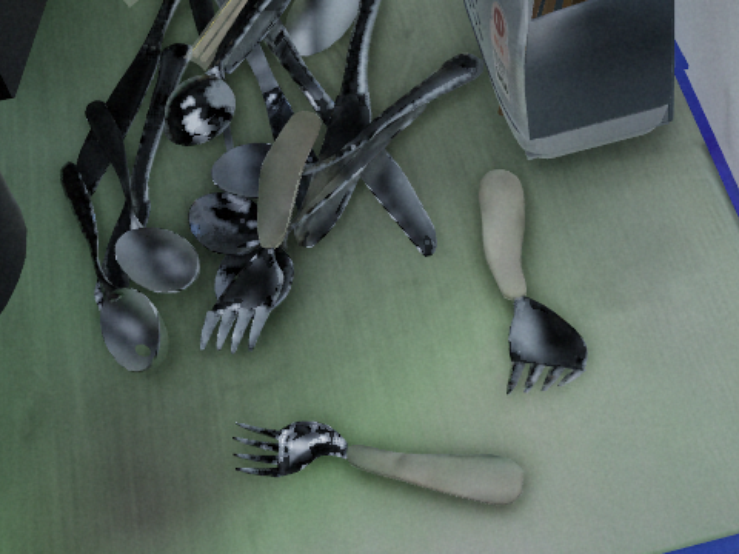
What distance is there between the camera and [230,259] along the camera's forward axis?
74.1 cm

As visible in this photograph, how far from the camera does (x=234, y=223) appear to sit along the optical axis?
0.757 metres

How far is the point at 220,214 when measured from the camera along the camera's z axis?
2.492 ft

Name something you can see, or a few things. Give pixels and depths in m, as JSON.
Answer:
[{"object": "spoon", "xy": [145, 325], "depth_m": 0.726}, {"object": "fork", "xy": [276, 197], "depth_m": 0.739}, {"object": "table knife", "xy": [353, 105], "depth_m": 0.787}]

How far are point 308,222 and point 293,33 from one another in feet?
0.463

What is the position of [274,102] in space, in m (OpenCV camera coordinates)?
(-0.054, -0.099, 0.800)

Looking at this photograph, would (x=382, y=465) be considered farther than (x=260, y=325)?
No

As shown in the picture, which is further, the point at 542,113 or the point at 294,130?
the point at 294,130

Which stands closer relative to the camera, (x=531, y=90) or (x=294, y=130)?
(x=531, y=90)

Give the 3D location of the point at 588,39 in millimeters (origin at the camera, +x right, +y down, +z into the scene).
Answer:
(105, -113, 670)

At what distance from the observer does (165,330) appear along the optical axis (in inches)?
27.84

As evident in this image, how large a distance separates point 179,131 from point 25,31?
1.365 feet

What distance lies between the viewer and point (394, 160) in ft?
2.502

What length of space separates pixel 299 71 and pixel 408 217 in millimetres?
127

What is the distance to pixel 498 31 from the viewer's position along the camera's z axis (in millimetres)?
688

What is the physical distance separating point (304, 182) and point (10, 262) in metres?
0.440

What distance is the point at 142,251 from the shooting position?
2.466ft

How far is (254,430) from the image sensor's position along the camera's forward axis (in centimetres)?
68.2
